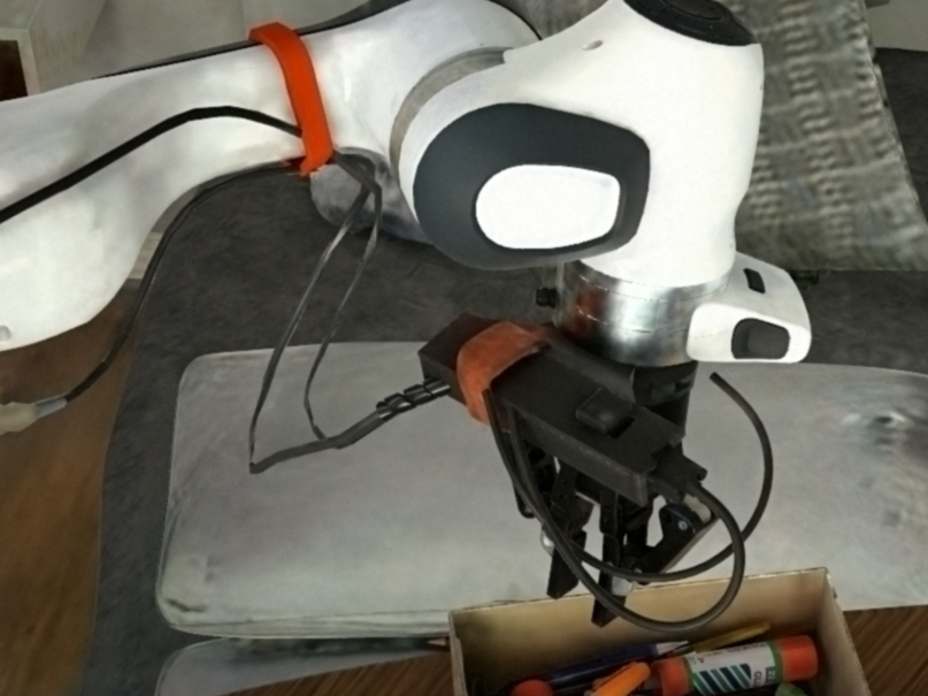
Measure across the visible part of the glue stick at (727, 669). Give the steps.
True size ≈ 7.6 cm
Endpoints: (662, 681), (781, 660)
Size in the image = √((781 − 662)² + (681 − 660)²) = 121 px
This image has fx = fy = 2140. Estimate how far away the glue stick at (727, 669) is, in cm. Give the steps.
Depth = focal length × true size ÷ size in the image = 2140 × 7.6 ÷ 121 = 134.4 cm
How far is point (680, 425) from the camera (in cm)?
111.4
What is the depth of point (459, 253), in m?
1.002
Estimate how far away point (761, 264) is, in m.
1.125
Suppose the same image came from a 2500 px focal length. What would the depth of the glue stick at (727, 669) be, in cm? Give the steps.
Depth = focal length × true size ÷ size in the image = 2500 × 7.6 ÷ 121 = 157.0 cm
